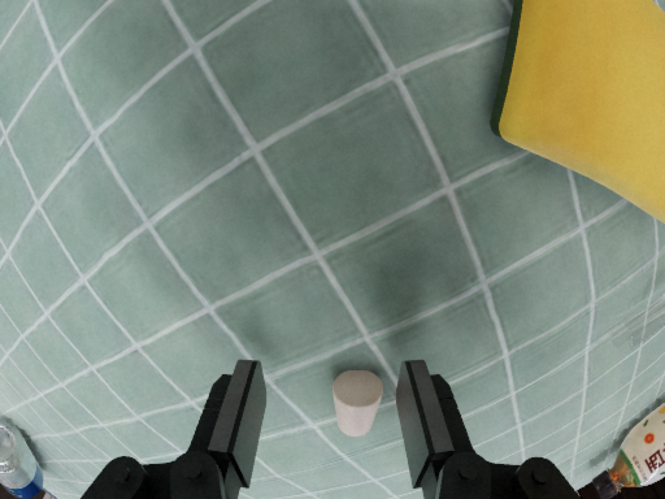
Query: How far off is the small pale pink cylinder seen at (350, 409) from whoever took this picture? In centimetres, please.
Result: 11.0 cm
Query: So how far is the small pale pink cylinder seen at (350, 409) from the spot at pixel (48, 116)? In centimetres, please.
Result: 16.3 cm
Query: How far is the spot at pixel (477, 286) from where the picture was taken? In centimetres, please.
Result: 10.9 cm
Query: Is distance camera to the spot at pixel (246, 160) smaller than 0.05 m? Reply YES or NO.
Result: NO
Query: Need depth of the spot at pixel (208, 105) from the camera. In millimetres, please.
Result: 87 mm
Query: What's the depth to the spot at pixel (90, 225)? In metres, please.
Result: 0.101 m
